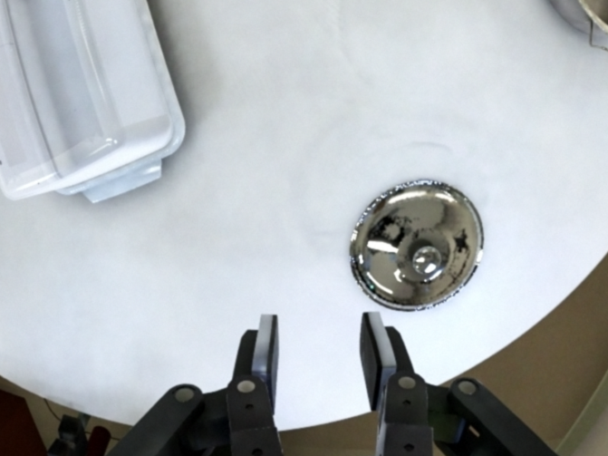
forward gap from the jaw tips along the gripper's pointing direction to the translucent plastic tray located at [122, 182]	0.074 metres
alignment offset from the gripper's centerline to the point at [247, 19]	left: 0.037 metres / up: 0.134 metres
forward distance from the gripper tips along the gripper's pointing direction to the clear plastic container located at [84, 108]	0.016 metres
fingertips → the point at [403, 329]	0.133 metres
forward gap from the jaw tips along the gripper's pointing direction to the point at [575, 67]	0.096 metres
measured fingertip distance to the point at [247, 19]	0.168 metres
